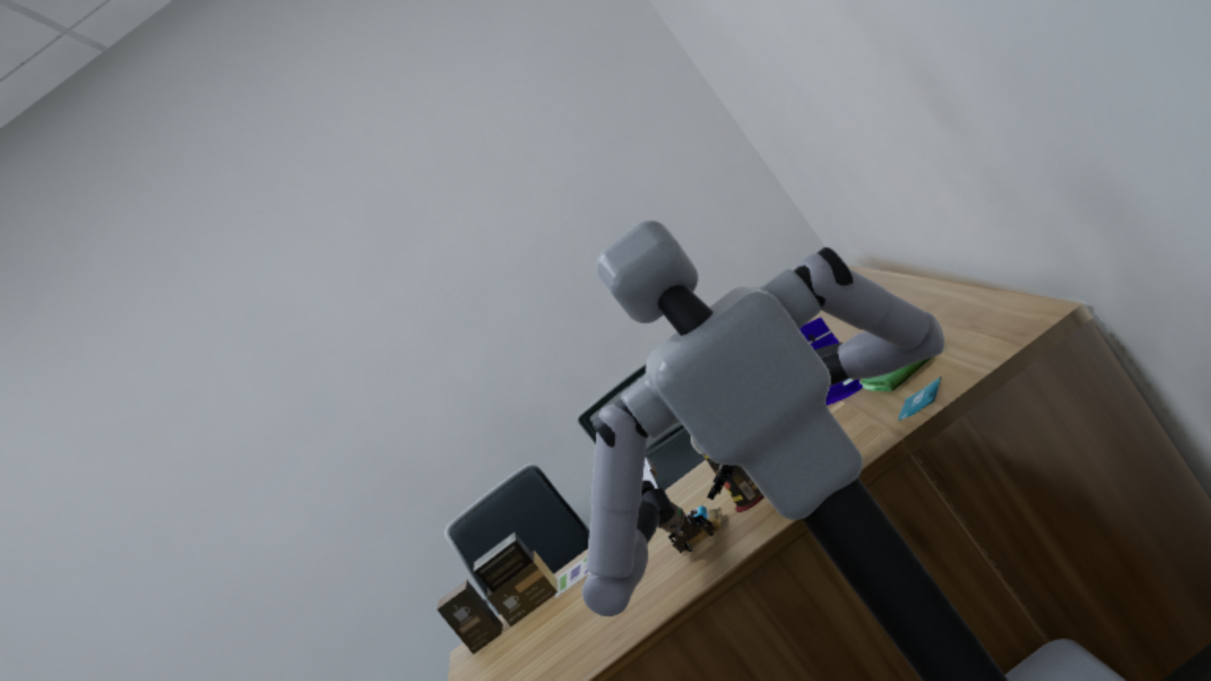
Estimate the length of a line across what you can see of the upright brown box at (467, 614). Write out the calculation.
Actual size: about 15.8 cm
Endpoints: (450, 593), (490, 642)
Size in the image = sqrt((490 - 450)^2 + (642 - 593)^2) = 63 px
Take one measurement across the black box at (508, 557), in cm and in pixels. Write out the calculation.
Actual size: about 13.9 cm
Endpoints: (480, 579), (526, 545)
Size in the image = sqrt((526 - 480)^2 + (579 - 545)^2) = 57 px
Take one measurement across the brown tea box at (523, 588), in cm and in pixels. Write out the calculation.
Actual size: about 16.2 cm
Endpoints: (497, 609), (548, 569)
Size in the image = sqrt((548 - 497)^2 + (609 - 569)^2) = 65 px
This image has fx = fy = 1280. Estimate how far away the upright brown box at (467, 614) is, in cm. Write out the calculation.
Depth = focal length * actual size / size in the image = 1280 * 15.8 / 63 = 321.0 cm
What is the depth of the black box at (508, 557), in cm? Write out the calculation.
Depth = focal length * actual size / size in the image = 1280 * 13.9 / 57 = 312.1 cm
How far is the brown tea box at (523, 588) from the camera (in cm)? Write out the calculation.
Depth = focal length * actual size / size in the image = 1280 * 16.2 / 65 = 319.0 cm
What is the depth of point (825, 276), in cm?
222.8
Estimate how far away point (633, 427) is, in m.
2.235
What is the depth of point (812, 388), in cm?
218.8
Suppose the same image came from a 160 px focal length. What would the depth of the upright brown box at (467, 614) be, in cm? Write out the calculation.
Depth = focal length * actual size / size in the image = 160 * 15.8 / 63 = 40.1 cm
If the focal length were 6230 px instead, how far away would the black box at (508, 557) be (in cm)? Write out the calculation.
Depth = focal length * actual size / size in the image = 6230 * 13.9 / 57 = 1519.2 cm
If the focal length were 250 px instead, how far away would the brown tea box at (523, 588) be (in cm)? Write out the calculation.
Depth = focal length * actual size / size in the image = 250 * 16.2 / 65 = 62.3 cm
